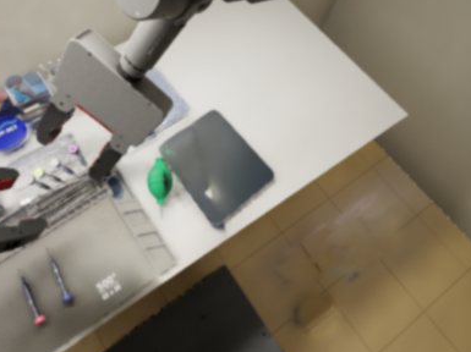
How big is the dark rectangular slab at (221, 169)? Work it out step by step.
Actual size ~ 24.1 cm
Opposite edges: (188, 125), (245, 202)
Apparent size = sqrt((245 - 188)**2 + (202 - 125)**2) = 96 px
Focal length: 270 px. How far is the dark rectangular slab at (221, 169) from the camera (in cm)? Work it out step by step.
Depth = focal length * actual size / apparent size = 270 * 24.1 / 96 = 67.8 cm
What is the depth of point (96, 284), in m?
0.58
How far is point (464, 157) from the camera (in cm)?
126.2
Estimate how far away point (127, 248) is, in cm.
60.8
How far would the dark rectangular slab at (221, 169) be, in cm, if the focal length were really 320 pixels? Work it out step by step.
Depth = focal length * actual size / apparent size = 320 * 24.1 / 96 = 80.3 cm
